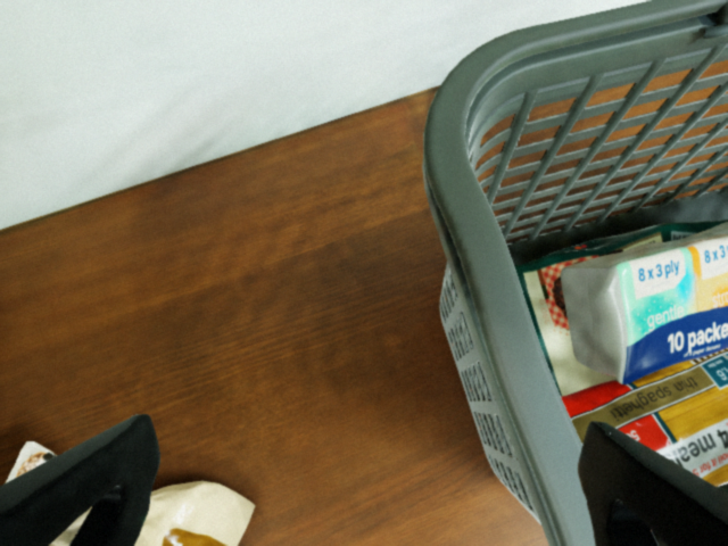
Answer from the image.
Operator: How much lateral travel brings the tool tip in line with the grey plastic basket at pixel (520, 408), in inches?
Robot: 2.1 inches to the right to line up with the grey plastic basket.
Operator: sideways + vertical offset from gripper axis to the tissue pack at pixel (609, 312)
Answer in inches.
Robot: The alignment correction needed for the tissue pack at pixel (609, 312) in the gripper's own frame is 5.4 inches to the right and 2.0 inches down.
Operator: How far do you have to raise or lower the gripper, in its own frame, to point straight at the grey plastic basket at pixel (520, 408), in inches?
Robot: For the arm to point straight at the grey plastic basket at pixel (520, 408), its up/down shift in gripper coordinates is 1.3 inches down.
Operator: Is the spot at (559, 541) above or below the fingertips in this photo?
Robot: The spot at (559, 541) appears below the fingertips in the photo.
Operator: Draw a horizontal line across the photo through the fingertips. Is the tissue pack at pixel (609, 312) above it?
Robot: Yes.
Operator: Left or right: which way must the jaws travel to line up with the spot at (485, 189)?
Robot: Right.
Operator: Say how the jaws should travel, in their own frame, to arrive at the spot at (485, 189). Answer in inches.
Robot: The TCP reaches the spot at (485, 189) after a tool-frame translation of 4.6 inches to the right, 1.5 inches down and 16.7 inches forward.
